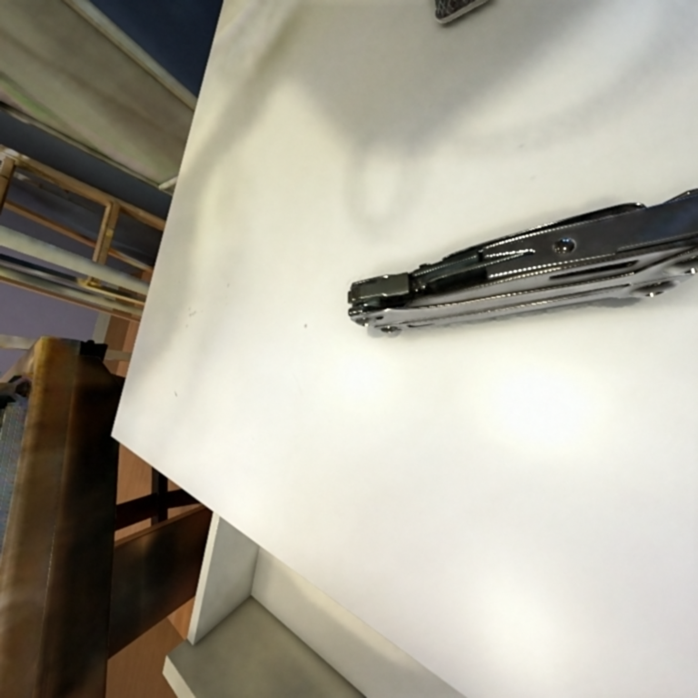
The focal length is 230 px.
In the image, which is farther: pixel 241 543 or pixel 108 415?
pixel 108 415

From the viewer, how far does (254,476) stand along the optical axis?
14.3 centimetres

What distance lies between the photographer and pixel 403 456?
0.10 meters

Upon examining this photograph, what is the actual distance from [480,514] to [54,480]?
408mm

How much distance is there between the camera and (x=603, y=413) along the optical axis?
7.7 cm

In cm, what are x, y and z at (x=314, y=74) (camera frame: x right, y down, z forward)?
(-2.7, -21.4, 18.2)

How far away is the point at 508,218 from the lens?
0.10 meters

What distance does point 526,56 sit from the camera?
108 millimetres

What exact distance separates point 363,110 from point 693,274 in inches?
7.14

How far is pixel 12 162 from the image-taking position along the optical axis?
817 millimetres

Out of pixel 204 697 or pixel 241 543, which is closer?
pixel 204 697

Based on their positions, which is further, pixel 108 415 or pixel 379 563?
pixel 108 415

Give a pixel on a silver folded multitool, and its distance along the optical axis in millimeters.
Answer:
[589, 256], 57 millimeters

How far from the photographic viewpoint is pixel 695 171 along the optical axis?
0.08 m

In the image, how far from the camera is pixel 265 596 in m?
0.29

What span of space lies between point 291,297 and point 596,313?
0.15 metres

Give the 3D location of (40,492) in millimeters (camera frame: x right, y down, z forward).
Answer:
(-318, 148, 240)

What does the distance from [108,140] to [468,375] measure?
86.5 cm
